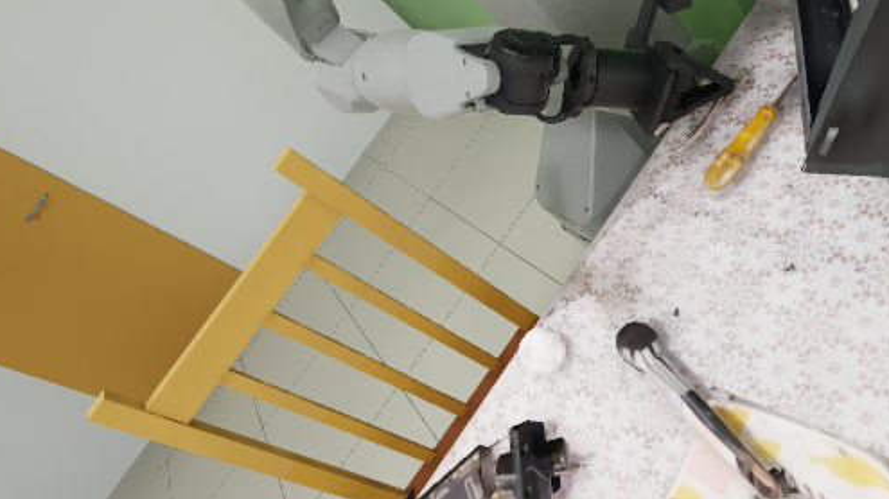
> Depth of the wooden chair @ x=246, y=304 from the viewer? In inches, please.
32.7 inches
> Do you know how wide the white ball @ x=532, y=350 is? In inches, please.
1.7 inches
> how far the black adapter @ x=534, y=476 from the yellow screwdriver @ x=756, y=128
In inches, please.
14.5 inches
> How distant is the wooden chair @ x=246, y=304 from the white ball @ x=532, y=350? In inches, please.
17.9 inches
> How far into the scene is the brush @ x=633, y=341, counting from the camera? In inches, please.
20.1 inches
